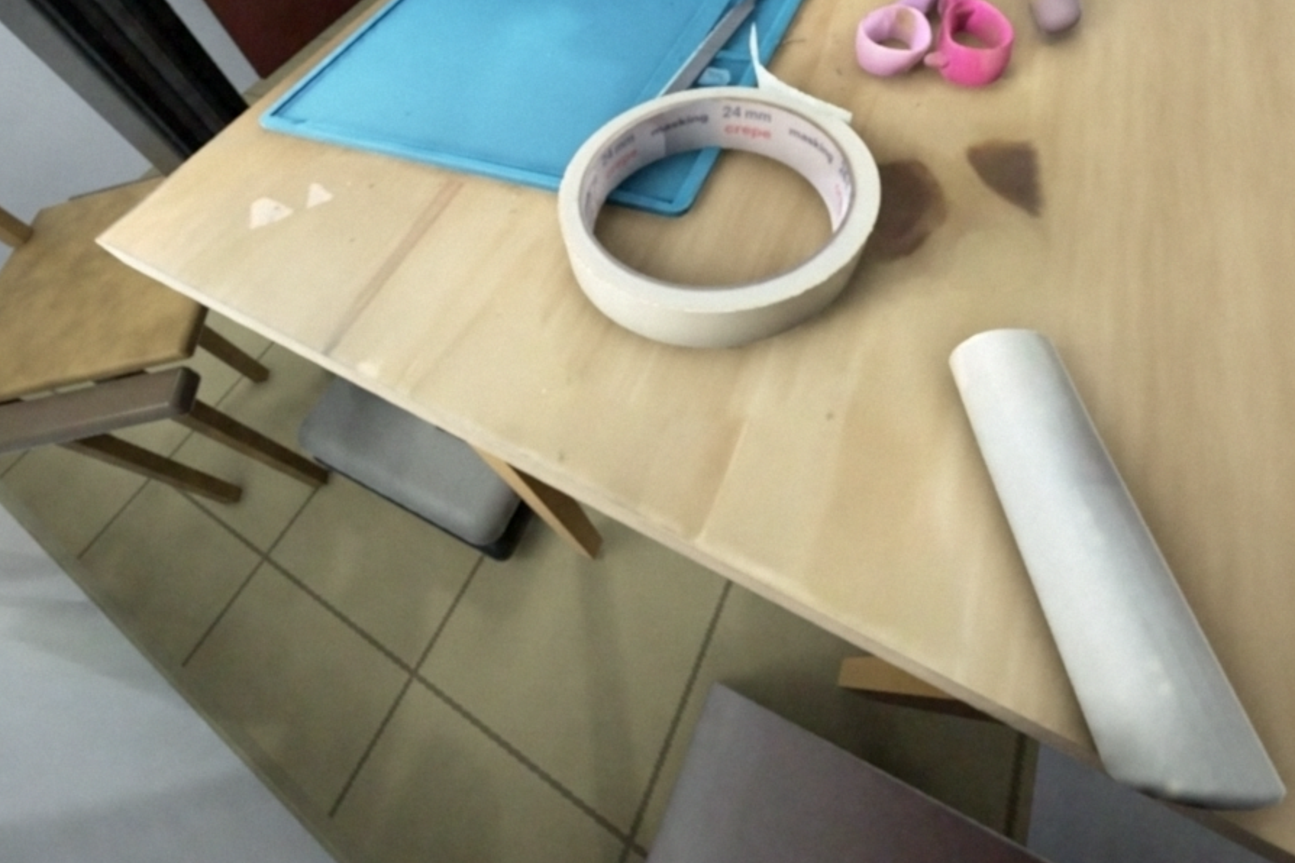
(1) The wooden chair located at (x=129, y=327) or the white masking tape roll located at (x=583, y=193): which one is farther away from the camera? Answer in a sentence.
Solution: It's the wooden chair.
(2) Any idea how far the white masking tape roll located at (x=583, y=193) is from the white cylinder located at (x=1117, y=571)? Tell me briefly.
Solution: Somewhere around 6.3 inches.
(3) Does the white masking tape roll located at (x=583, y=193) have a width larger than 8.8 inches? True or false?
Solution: false
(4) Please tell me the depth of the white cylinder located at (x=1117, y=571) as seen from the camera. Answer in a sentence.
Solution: I'd estimate 3.8 inches.
